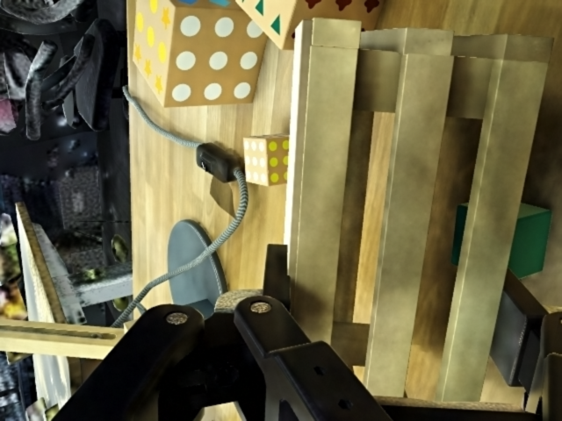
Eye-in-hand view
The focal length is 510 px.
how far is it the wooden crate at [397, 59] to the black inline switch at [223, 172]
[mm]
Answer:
291 mm
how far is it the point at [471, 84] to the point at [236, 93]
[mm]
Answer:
257 mm
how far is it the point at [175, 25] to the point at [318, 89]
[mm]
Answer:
218 mm
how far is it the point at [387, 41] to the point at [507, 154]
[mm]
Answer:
44 mm
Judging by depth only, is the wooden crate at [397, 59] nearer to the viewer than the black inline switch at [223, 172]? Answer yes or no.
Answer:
Yes
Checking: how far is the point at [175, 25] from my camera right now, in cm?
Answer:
31.2 cm
